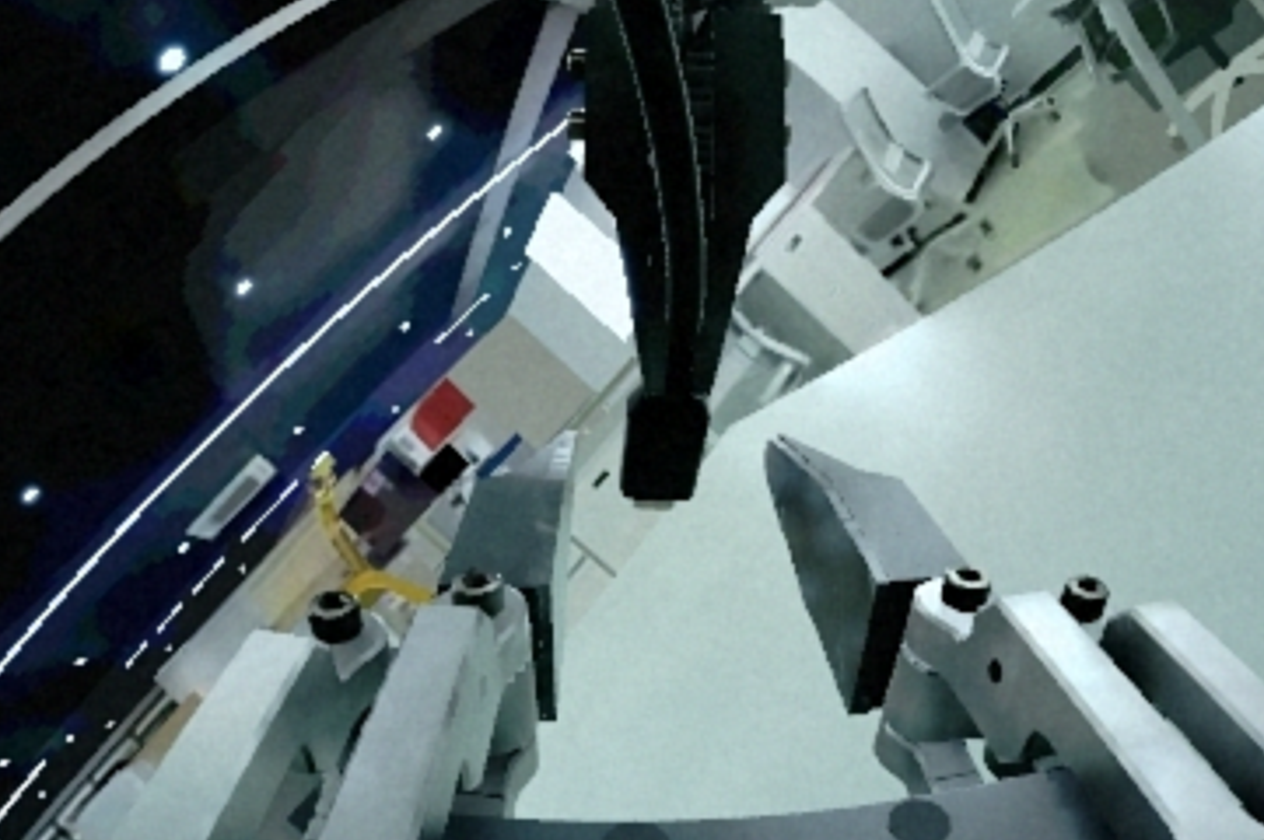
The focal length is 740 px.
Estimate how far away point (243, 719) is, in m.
0.04
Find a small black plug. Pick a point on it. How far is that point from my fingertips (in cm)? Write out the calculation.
Where the fingertips would meet: at (672, 451), depth: about 13.5 cm
Small black plug: at (663, 439), depth: about 12.4 cm
Ahead = object depth - fingertip depth = 12.4 - 13.5 = -1.1 cm
Right of the fingertips: about -0.2 cm
Down from the fingertips: about -0.4 cm
Total distance = sqrt(ahead^2 + right^2 + down^2) = sqrt((-1.1)^2 + (-0.2)^2 + (-0.4)^2) = 1.2 cm
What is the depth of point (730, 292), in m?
0.11
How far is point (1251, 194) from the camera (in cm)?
25.7
